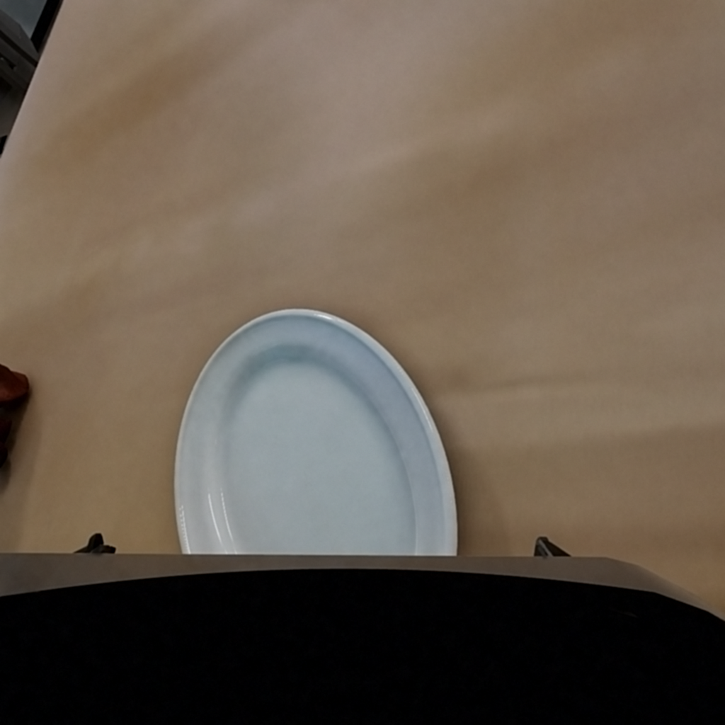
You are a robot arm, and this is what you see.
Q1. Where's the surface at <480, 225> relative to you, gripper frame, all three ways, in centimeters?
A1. right by 5.9 centimeters, up by 1.6 centimeters, forward by 16.8 centimeters

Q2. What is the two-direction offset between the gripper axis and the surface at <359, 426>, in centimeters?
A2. right by 0.7 centimeters, down by 5.3 centimeters

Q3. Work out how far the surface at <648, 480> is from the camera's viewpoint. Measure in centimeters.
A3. approximately 18.5 centimeters

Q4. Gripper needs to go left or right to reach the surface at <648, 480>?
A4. right

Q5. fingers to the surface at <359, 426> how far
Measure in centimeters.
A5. approximately 13.0 centimeters

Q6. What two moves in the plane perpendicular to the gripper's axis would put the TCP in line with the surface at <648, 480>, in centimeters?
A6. right by 9.5 centimeters, down by 3.1 centimeters

